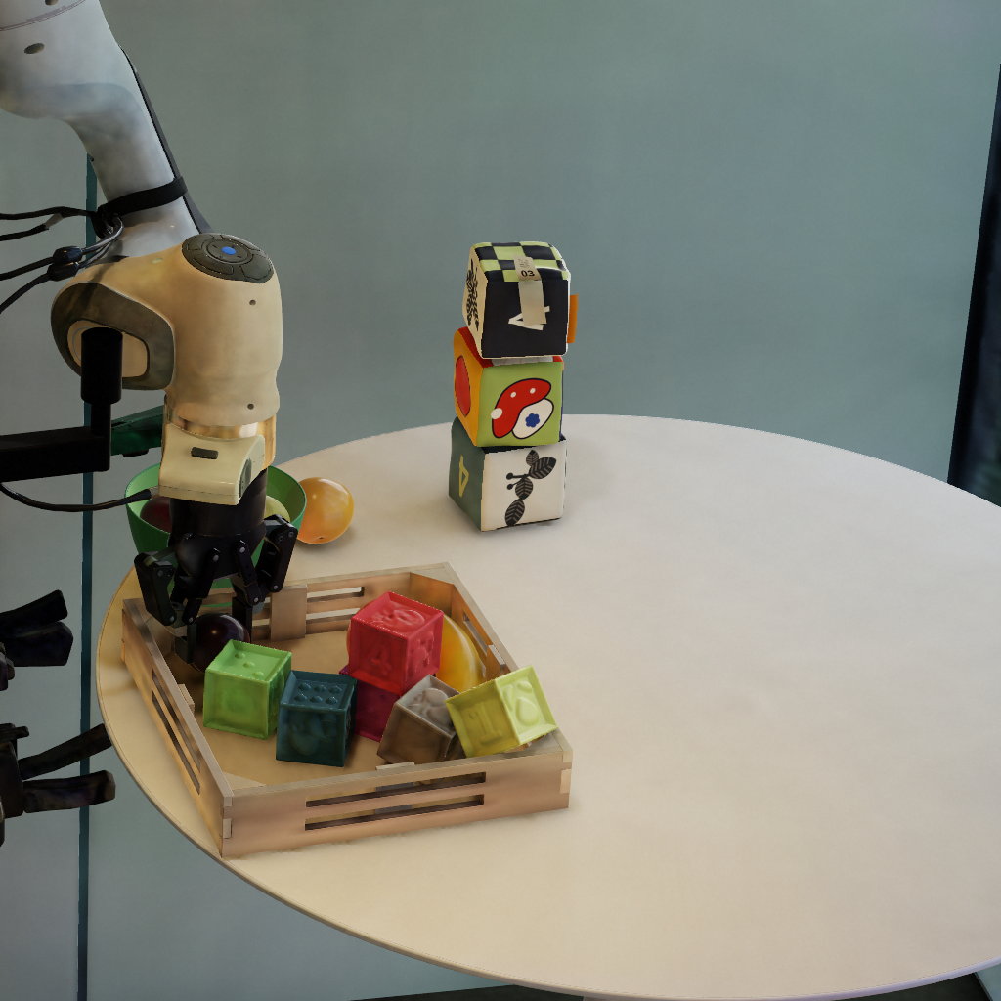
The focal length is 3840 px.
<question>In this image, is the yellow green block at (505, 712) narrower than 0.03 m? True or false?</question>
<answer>false</answer>
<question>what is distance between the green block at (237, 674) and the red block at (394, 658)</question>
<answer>They're about 0.13 m apart.</answer>
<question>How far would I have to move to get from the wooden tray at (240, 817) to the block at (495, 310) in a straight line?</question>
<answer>Looks like 0.58 m.</answer>
